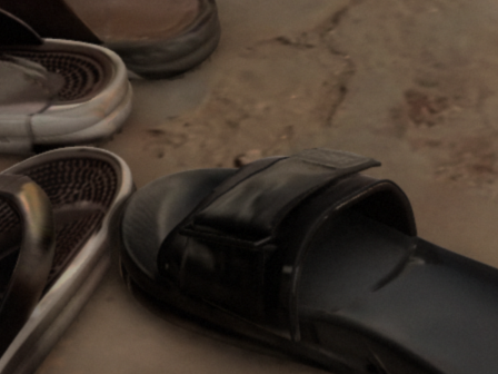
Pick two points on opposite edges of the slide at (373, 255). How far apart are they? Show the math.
Real size ~ 11.0 cm
Endpoints: (328, 371), (400, 187)
Size in the image = sqrt((400 - 328)**2 + (371 - 187)**2) = 198 px
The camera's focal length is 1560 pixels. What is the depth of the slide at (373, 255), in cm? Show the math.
Distance from the camera = focal length * real size / size in the image = 1560 * 11.0 / 198 = 86.7 cm
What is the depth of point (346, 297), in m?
0.836
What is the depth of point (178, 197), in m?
0.911
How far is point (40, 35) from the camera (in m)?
1.051
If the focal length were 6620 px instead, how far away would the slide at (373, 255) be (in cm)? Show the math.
Distance from the camera = focal length * real size / size in the image = 6620 * 11.0 / 198 = 367.8 cm
